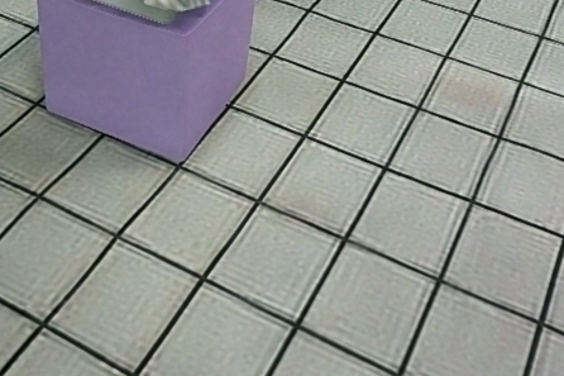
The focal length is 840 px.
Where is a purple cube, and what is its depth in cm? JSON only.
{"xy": [86, 60], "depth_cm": 34.4}
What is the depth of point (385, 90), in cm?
39.8
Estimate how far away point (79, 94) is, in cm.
35.9
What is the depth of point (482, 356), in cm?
28.5
